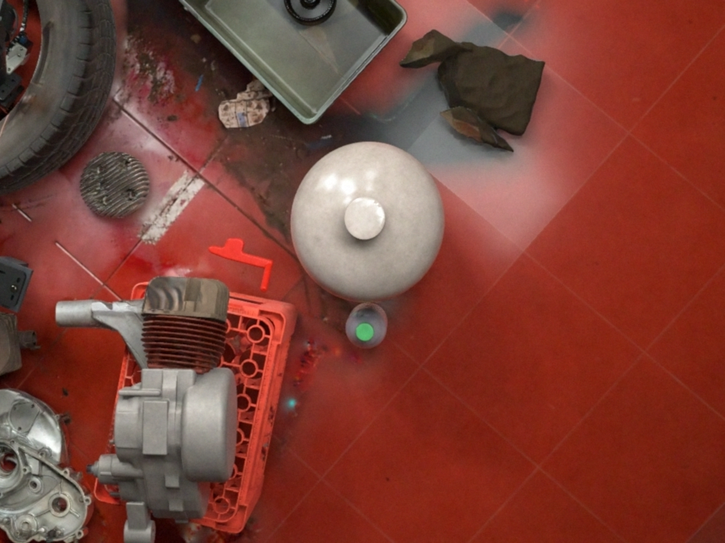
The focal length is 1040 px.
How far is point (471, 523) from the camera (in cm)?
205.8
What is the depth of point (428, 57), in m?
1.946
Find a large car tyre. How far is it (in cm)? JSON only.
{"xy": [69, 86], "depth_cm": 193.4}
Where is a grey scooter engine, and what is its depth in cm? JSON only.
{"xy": [163, 458], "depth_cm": 166.6}
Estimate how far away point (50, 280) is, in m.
2.171
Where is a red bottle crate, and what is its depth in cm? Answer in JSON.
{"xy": [226, 520], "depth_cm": 186.3}
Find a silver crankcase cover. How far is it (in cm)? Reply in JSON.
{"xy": [30, 487], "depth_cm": 213.7}
